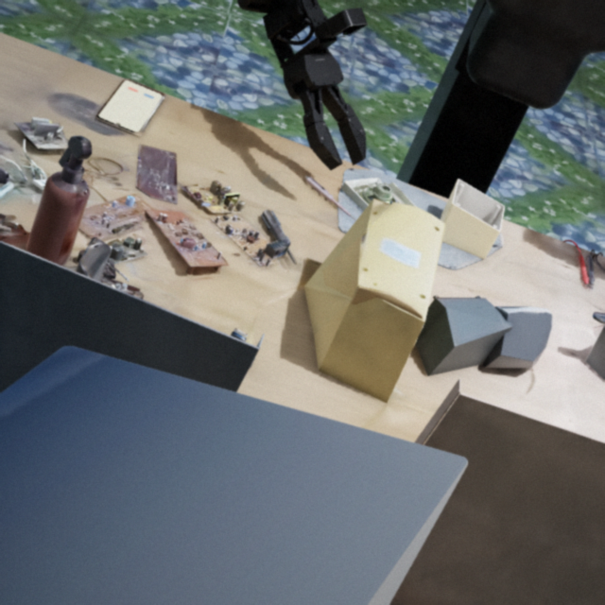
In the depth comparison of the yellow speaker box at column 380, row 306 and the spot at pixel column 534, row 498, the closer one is the spot at pixel column 534, row 498.
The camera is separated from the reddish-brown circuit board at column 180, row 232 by 2.23 m.
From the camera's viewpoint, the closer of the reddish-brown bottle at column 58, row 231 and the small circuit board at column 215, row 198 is the reddish-brown bottle.
